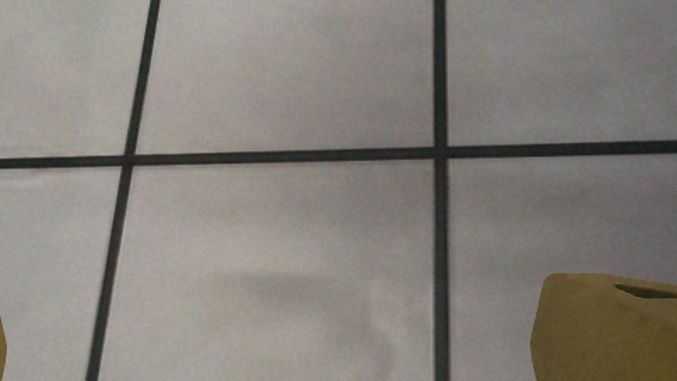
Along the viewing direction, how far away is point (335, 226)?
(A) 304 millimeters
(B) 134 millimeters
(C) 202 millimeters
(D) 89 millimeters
C

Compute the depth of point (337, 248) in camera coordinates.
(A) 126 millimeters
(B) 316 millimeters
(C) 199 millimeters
C

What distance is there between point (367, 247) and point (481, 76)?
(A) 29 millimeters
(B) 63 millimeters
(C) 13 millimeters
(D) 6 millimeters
B

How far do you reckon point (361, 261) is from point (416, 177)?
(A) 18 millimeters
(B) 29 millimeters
B

